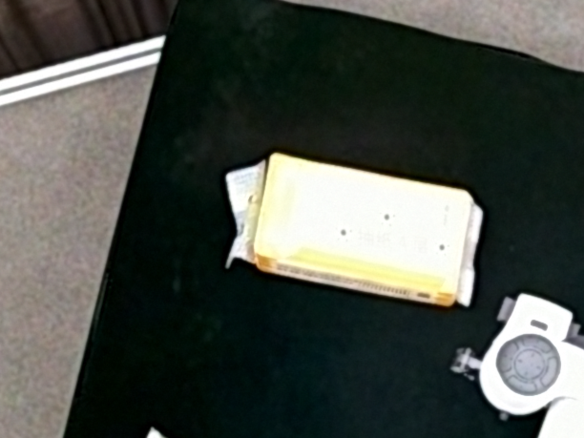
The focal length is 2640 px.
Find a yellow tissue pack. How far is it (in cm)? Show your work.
Position in the image: (311, 223)
Edges: (232, 206), (475, 249)
Span in pixels = √((475 - 232)² + (249 - 206)²) = 247 px
Actual span ≈ 31.9 cm
Distance from the camera = focal length × actual span / span in pixels = 2640 × 31.9 / 247 = 341.0 cm
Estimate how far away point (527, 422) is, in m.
3.43
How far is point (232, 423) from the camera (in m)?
3.40
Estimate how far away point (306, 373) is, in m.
3.42
